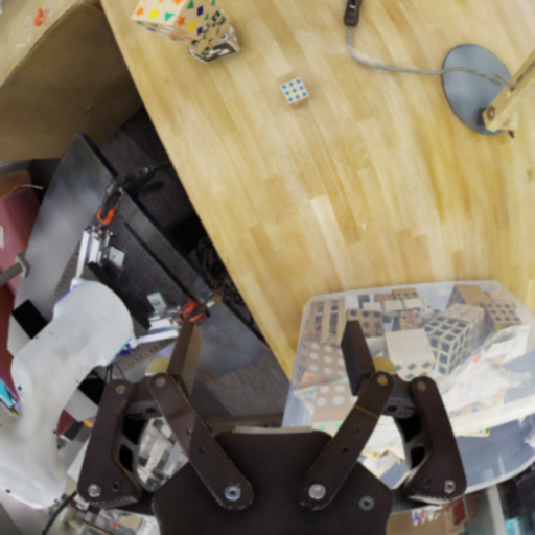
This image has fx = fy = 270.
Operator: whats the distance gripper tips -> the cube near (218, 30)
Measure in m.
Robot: about 0.330 m
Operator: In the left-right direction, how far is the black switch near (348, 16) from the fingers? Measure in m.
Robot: 0.107 m to the right
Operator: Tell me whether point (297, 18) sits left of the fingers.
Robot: no
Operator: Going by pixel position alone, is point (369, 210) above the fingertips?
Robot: yes
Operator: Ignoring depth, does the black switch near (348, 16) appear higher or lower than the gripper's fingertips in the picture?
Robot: higher
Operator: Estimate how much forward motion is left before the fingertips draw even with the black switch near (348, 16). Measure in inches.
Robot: about 10.3 in
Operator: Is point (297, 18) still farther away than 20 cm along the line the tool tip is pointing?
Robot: yes
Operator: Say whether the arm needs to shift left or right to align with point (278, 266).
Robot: right
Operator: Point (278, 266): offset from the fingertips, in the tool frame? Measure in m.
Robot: 0.016 m to the right, 0.122 m down, 0.263 m forward
